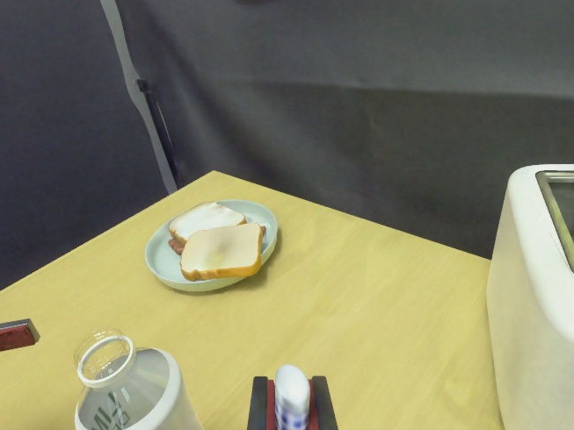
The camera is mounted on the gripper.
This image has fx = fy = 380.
<question>When you look at this picture and think about how far things are from the camera, which would you say is nearer, point (337, 256) or point (195, 396)?</question>
<answer>point (195, 396)</answer>
<question>When you look at this picture and think about how far things are from the camera, which would you say is nearer, point (555, 225) or the bread slice at (203, 254)?</question>
<answer>point (555, 225)</answer>
<question>When you look at this picture and think about how far things are from the camera, which would you say is nearer, point (523, 357) or point (177, 223)?</question>
<answer>point (523, 357)</answer>
<question>When you look at this picture and think about how far things are from the camera, which would you say is nearer, point (196, 254) or point (383, 404)?</question>
<answer>point (383, 404)</answer>
<question>If you stretched a string from the bread slice at (203, 254) straight to point (177, 223), how long would it be? Use m.</question>
<answer>about 0.128m</answer>
<question>How far off is point (196, 254) from point (523, 357)? Use m.</question>
<answer>about 0.385m</answer>
<question>distance point (195, 396) and point (383, 404)
Use m.</question>
<answer>about 0.192m</answer>
